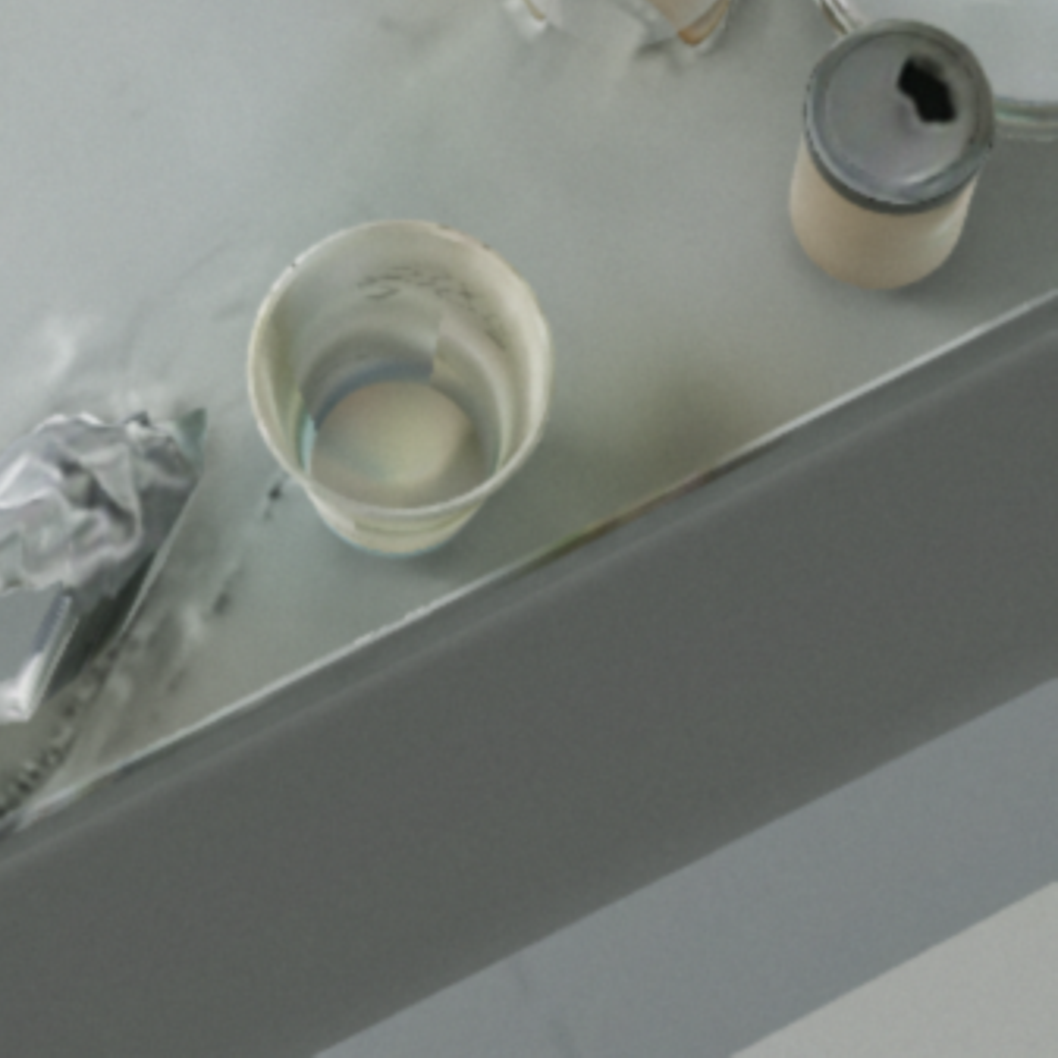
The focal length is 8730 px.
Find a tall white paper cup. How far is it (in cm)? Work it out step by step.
Position in the image: (390, 315)
Edges: (295, 479), (511, 264)
Size in pixels = √((511 − 295)² + (479 − 264)²) = 305 px
Actual size ≈ 9.3 cm
Depth = focal length × actual size / size in pixels = 8730 × 9.3 / 305 = 266.2 cm
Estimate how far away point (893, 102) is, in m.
2.641
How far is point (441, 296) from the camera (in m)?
2.667
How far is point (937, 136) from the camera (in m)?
2.637
